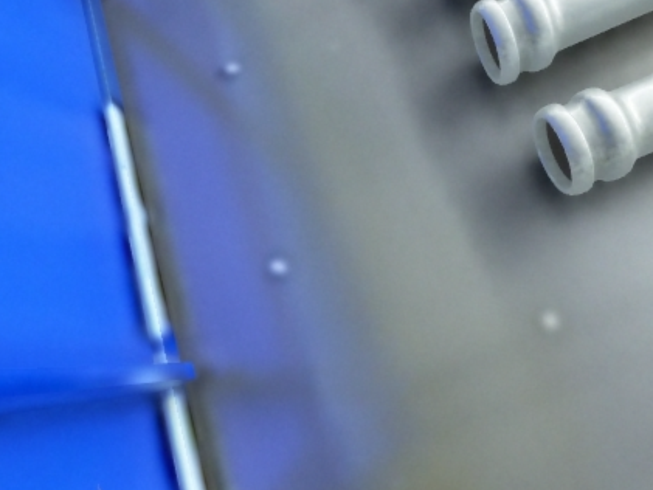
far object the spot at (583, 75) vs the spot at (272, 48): The spot at (272, 48).
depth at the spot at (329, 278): 0.08 metres.
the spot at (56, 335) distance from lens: 0.07 metres.
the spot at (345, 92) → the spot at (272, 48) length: 0.02 metres.
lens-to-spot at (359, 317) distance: 0.08 metres.
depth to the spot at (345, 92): 0.09 metres.
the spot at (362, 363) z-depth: 0.08 metres.
